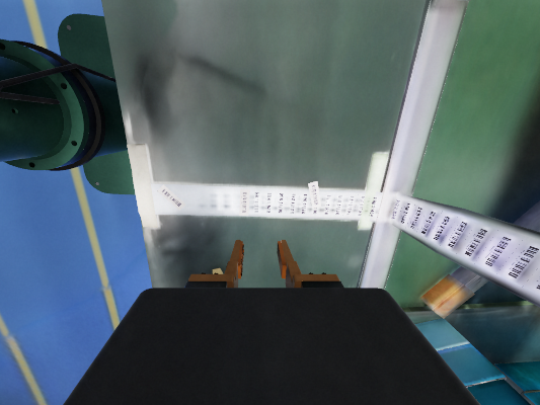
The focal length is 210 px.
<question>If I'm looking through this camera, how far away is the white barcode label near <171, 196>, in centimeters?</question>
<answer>Roughly 23.3 cm.</answer>
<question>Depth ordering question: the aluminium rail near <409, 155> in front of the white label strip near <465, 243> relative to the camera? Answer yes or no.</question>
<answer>No.</answer>
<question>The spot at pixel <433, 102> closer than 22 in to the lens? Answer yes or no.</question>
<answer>Yes.</answer>
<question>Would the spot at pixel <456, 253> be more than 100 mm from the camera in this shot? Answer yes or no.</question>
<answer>Yes.</answer>
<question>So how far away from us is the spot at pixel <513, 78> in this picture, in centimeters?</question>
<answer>Roughly 25.2 cm.</answer>
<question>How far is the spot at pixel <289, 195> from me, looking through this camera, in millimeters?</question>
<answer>Roughly 256 mm.</answer>
